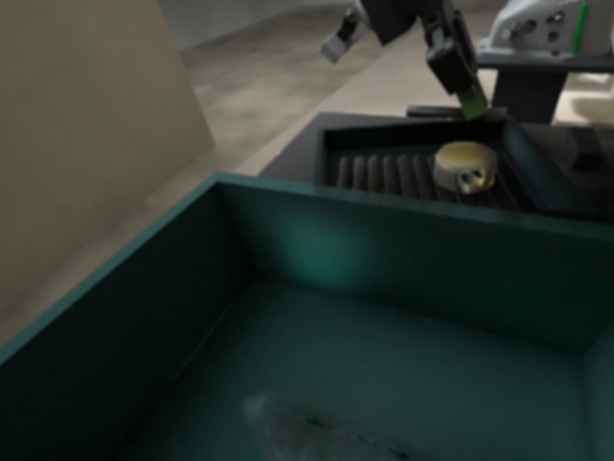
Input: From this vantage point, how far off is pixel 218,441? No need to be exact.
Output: Around 0.23 meters.
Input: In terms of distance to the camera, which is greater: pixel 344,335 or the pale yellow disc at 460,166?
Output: The more distant is the pale yellow disc at 460,166.
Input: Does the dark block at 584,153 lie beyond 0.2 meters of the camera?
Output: yes
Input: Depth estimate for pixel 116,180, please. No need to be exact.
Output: About 1.76 meters from the camera.
